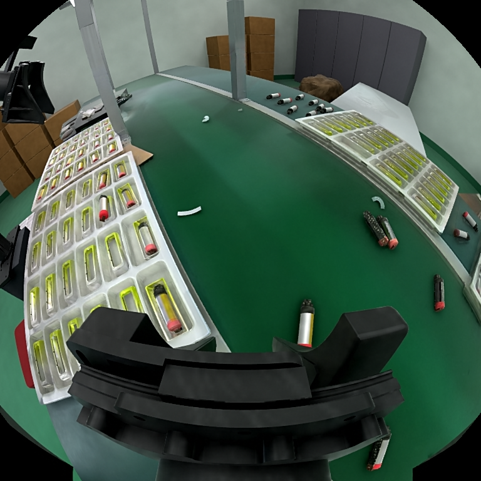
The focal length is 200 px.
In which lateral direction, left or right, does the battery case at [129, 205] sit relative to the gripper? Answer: left
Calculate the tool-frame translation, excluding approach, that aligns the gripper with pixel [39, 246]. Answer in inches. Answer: left by 16.8, then up by 0.4
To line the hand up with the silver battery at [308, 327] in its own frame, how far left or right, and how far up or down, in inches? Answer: right by 2.9, then down by 1.7
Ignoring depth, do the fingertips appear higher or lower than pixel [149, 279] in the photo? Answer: lower
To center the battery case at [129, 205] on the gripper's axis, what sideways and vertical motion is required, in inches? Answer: left by 7.9, then up by 2.5
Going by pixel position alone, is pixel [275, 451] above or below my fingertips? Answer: below
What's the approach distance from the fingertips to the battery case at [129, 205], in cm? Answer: 20.7
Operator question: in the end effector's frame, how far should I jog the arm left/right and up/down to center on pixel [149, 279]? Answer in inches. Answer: left by 5.1, then down by 0.7
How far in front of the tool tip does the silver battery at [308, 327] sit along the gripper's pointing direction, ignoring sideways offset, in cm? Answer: 5.1
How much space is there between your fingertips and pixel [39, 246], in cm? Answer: 44.9
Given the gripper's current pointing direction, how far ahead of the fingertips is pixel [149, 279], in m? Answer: 0.109
